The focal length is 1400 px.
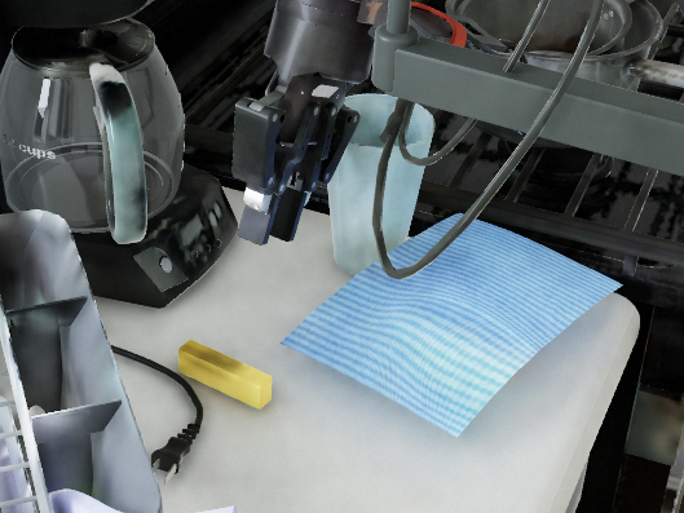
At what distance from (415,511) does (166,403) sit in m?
0.198

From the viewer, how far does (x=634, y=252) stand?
3.739 ft

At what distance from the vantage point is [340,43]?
0.930 meters

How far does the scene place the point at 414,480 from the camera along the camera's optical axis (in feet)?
3.100

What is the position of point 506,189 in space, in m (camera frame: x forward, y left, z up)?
(1.323, -0.154, 0.063)

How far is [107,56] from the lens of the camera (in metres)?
1.045

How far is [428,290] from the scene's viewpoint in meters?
1.055

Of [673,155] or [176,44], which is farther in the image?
[176,44]

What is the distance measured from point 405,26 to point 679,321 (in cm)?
51.7

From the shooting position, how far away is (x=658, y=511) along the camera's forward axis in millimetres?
1279

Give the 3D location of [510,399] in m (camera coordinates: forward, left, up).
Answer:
(1.020, -0.121, -0.104)

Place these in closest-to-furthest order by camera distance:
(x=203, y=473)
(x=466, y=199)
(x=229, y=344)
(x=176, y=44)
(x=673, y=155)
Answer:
(x=673, y=155) → (x=203, y=473) → (x=229, y=344) → (x=466, y=199) → (x=176, y=44)

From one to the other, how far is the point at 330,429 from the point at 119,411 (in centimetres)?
24.9

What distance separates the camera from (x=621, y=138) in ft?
2.340

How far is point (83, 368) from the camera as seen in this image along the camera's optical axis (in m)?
0.817

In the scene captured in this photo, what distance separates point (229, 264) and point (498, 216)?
227mm

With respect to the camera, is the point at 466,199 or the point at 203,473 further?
the point at 466,199
